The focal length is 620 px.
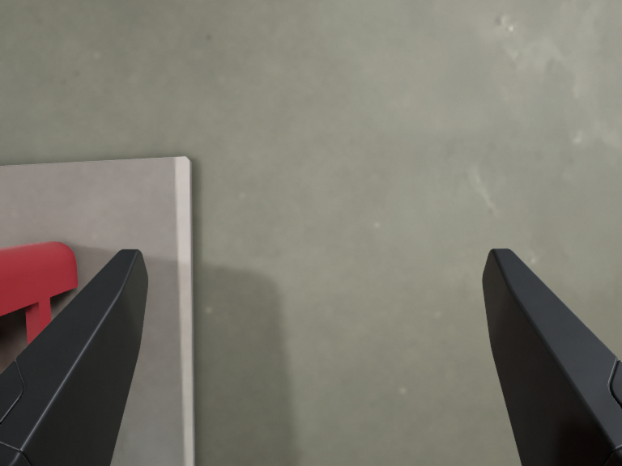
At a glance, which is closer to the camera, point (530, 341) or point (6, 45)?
point (530, 341)

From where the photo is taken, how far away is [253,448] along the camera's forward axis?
1.891 feet

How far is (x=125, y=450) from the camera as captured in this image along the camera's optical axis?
1.846 ft

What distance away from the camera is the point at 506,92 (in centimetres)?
61.7

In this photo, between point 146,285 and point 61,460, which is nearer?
point 61,460

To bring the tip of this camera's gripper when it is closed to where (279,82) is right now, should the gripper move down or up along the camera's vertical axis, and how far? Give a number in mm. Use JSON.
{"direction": "up", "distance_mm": 156}

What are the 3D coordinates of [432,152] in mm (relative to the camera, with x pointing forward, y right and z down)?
(609, 120, -79)

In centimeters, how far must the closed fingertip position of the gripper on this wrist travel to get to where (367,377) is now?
47.2

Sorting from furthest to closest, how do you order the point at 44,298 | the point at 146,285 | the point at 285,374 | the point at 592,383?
the point at 285,374
the point at 44,298
the point at 146,285
the point at 592,383

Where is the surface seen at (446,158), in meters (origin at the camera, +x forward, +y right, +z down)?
(0.609, 0.133, -0.073)

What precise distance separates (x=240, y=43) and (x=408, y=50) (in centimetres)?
16.7

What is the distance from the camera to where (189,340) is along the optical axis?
574 millimetres

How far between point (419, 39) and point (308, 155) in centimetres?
16.4

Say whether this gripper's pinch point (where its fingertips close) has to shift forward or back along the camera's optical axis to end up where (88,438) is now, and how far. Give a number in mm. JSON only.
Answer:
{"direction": "back", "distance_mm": 26}

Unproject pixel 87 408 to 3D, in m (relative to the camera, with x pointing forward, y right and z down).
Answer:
(0.106, -0.038, 0.030)

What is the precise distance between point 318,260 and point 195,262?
118mm

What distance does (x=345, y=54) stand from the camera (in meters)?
0.619

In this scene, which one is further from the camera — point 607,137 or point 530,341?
point 607,137

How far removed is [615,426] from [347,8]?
0.592 meters

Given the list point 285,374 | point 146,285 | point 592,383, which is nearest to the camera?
point 592,383

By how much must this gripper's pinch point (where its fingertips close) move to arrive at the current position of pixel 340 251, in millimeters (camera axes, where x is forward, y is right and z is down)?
(464, 28, 10)

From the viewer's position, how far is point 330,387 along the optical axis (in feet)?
1.914

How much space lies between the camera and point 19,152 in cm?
60.4

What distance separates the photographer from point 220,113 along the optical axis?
61.1 cm

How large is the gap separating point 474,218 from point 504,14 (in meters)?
0.211

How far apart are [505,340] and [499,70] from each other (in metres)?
0.551

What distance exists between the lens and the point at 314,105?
613 millimetres
